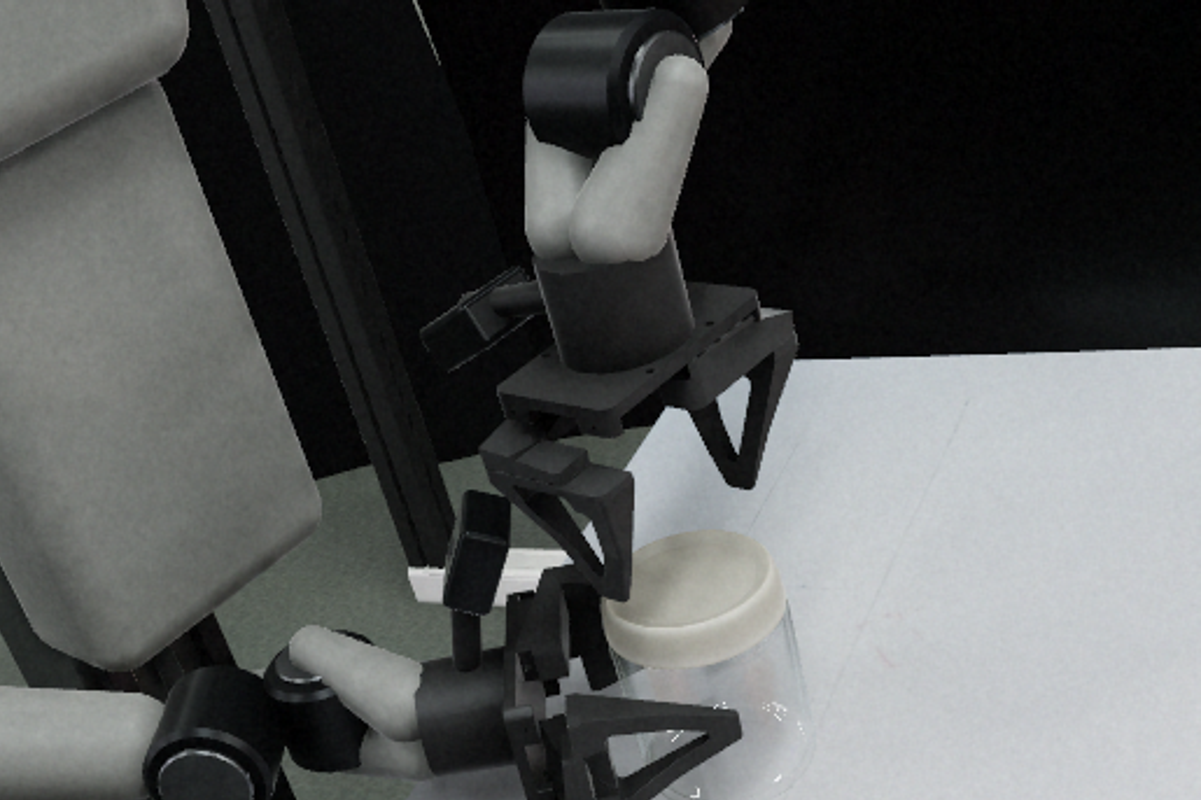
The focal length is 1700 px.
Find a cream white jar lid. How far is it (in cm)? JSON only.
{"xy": [679, 584], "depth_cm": 77.3}
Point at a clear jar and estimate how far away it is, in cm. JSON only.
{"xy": [766, 738], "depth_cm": 77.2}
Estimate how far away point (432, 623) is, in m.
2.240
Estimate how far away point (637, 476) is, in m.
1.078
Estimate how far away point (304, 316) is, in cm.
253.1
